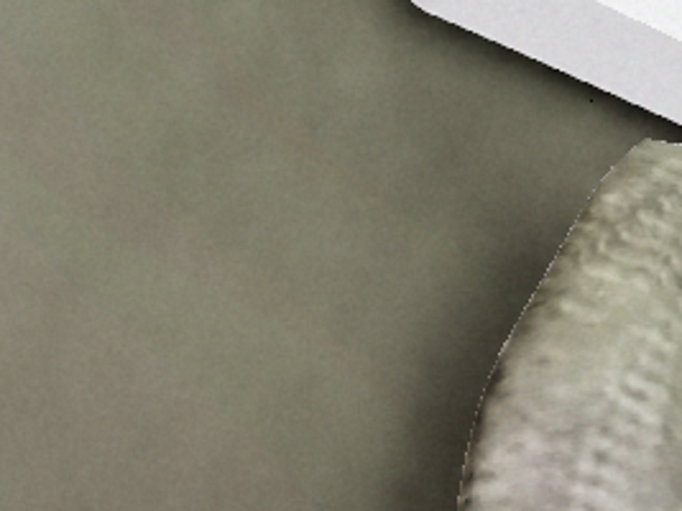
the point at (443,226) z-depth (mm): 930
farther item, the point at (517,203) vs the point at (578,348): point at (517,203)
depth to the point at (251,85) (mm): 896
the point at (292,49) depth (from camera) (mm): 913
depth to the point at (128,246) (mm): 845
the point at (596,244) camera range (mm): 848
